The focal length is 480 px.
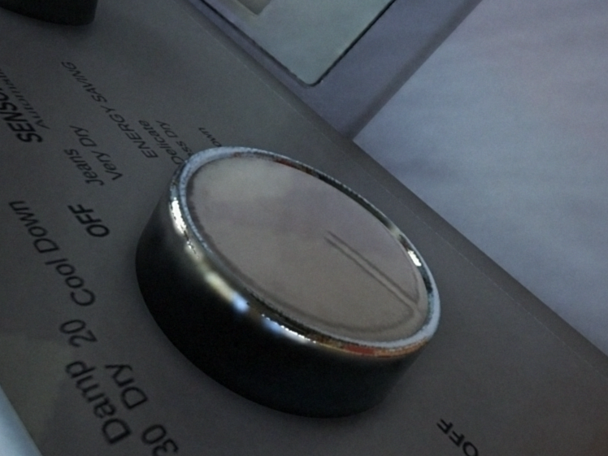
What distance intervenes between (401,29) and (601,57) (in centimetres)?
9.3

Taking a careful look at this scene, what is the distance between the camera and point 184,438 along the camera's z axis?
0.075 metres

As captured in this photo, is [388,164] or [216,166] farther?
[388,164]

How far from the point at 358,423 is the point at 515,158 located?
0.164 m

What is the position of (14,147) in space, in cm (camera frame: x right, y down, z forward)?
(-6.4, -1.8, 11.0)

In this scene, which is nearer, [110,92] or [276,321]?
[276,321]

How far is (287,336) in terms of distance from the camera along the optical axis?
0.262 ft

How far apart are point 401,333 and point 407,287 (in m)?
0.017

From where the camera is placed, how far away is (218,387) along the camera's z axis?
0.085 m

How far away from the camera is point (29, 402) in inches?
2.70

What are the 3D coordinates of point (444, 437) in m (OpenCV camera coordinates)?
(0.031, 0.046, 0.103)

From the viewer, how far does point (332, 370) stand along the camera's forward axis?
0.084 m

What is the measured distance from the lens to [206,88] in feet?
0.633

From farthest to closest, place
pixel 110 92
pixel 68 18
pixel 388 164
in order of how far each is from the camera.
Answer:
pixel 388 164 > pixel 68 18 > pixel 110 92

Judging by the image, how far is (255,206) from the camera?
0.104m

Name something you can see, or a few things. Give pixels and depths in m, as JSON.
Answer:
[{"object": "dryer timer dial", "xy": [306, 249], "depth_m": 0.100}]

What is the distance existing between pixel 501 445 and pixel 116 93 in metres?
0.146

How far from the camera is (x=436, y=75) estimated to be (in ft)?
0.772
